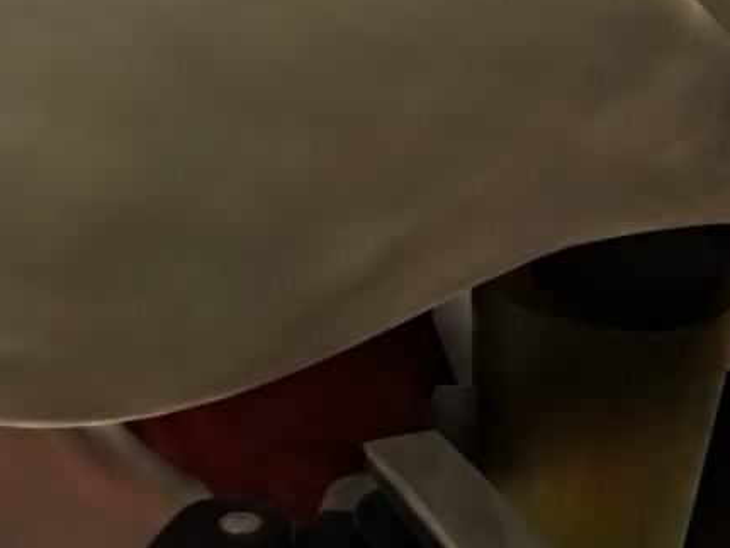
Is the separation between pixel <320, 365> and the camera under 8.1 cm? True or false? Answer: false
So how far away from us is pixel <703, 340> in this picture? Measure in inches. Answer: 5.7 in
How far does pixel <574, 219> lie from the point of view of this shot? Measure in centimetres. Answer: 8.6 cm
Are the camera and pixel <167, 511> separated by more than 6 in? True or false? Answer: true
